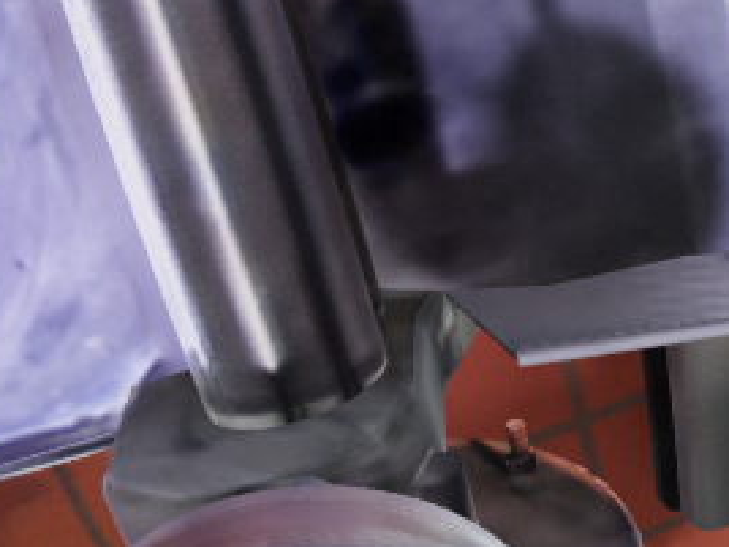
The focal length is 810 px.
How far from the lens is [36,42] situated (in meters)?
0.19

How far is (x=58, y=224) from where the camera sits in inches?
8.00

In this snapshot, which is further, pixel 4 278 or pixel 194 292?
pixel 4 278

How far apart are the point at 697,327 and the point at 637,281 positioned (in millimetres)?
21

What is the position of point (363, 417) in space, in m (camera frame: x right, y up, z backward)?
(0.000, -0.029, -0.160)

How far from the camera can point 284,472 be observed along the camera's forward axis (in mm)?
147

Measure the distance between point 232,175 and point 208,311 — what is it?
0.094 ft

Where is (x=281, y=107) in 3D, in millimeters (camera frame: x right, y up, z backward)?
(-16, 33, -157)

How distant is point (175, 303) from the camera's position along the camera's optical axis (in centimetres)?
16.7

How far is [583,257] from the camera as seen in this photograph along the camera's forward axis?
7.75 inches

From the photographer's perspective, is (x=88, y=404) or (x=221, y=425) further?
(x=88, y=404)

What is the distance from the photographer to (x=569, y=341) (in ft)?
0.65

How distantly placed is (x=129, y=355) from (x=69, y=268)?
29mm

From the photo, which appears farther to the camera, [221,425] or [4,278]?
[4,278]

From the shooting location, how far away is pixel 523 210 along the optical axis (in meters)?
0.20

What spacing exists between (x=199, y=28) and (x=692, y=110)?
113 millimetres

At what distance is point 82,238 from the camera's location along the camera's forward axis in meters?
0.20

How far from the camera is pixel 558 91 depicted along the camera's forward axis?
0.18 metres

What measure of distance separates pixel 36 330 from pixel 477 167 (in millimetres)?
126

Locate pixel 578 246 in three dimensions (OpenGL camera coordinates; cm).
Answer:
(5.3, 0.7, -19.6)

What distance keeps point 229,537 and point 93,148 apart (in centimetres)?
14.3
